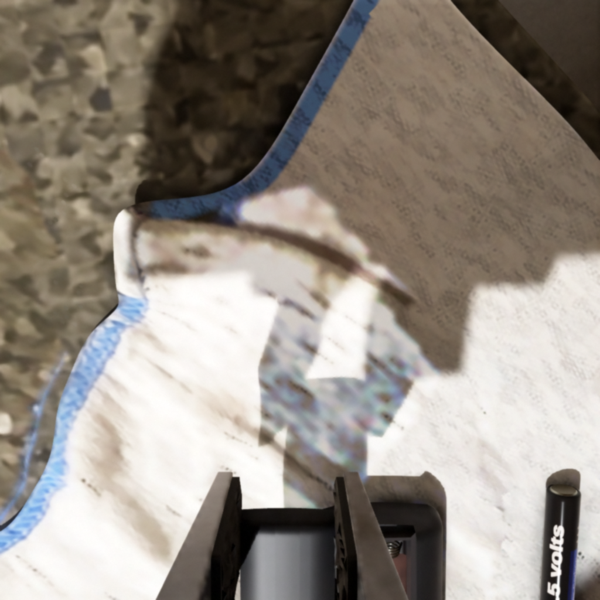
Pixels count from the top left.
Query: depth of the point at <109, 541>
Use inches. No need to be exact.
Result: ~8 in
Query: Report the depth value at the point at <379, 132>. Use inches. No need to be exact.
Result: ~8 in
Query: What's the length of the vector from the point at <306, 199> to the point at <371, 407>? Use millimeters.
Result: ~67 mm
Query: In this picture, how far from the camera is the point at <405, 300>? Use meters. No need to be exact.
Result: ~0.20 m
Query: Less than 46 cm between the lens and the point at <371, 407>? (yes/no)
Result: yes
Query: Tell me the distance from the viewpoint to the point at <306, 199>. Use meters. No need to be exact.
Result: ~0.20 m
